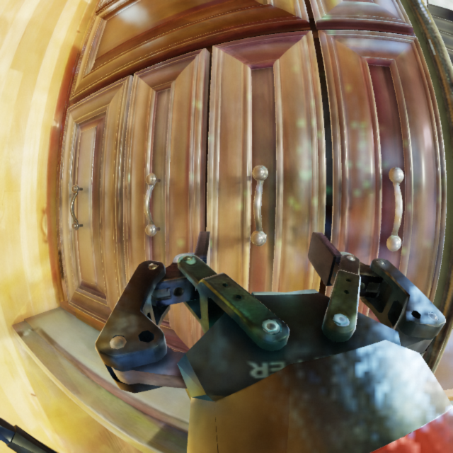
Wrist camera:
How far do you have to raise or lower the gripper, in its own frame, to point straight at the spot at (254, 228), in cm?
down: 4.3
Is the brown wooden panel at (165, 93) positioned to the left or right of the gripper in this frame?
left
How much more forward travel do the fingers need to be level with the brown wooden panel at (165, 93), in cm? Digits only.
24.8
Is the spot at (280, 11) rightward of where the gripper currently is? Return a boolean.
True
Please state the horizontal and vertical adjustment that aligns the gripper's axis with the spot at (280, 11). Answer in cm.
right: 6.3; up: 28.4
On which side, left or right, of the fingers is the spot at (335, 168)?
right
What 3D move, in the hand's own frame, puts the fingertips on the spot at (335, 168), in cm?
right: 10.4; up: 4.2; forward: 9.8
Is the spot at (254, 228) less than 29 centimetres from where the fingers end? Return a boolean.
True
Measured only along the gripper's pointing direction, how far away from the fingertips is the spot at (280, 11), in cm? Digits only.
19.5
